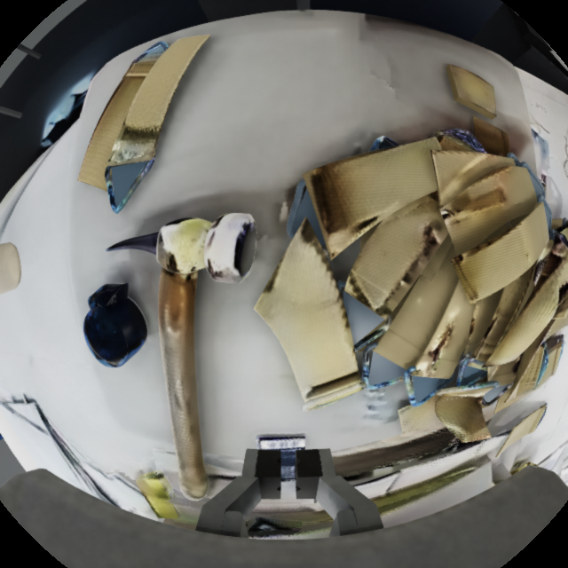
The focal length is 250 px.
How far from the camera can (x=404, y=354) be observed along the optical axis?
0.144 metres

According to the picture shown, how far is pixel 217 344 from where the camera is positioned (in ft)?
0.541

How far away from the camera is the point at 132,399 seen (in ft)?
0.608

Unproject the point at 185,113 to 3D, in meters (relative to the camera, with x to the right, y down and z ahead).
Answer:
(-0.070, -0.122, 0.137)

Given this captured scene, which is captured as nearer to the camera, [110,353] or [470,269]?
[470,269]

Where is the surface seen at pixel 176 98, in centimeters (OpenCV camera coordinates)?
(-8.0, -13.8, 13.4)

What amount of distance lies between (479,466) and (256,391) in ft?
0.780

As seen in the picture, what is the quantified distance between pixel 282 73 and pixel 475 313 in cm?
21.0

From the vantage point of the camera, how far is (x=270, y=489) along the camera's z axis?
0.237 ft

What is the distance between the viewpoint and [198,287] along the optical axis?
0.522 ft

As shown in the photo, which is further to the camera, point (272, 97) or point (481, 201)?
point (272, 97)

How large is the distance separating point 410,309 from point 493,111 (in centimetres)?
17.4

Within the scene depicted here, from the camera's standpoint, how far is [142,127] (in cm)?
13.2

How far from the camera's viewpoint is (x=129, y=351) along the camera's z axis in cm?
14.8

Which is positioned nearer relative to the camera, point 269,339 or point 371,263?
point 371,263

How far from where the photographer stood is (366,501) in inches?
2.18

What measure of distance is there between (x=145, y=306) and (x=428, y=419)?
0.243 m
